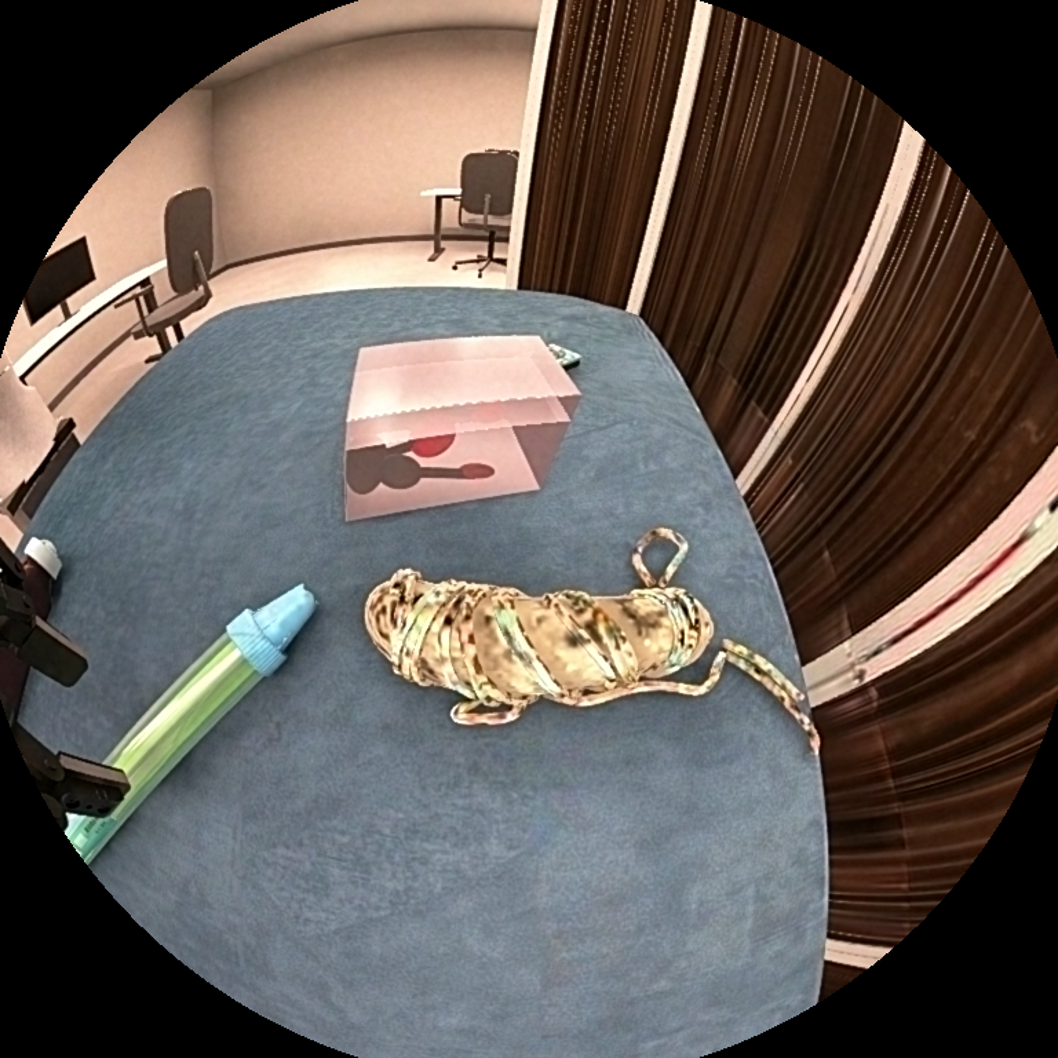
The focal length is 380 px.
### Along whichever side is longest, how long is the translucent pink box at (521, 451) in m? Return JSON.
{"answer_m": 0.126}

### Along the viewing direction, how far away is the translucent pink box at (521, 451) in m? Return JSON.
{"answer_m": 0.221}

